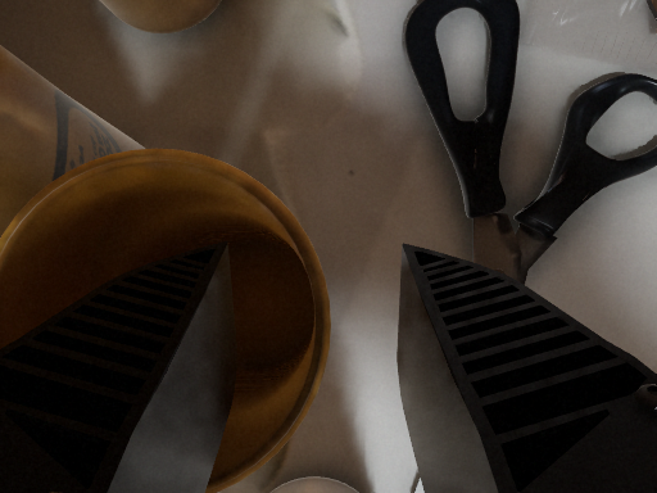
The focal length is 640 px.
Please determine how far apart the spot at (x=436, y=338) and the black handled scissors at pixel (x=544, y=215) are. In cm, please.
17.9
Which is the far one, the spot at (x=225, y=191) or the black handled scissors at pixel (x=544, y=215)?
black handled scissors at pixel (x=544, y=215)
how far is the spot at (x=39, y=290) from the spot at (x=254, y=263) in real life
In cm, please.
11.9
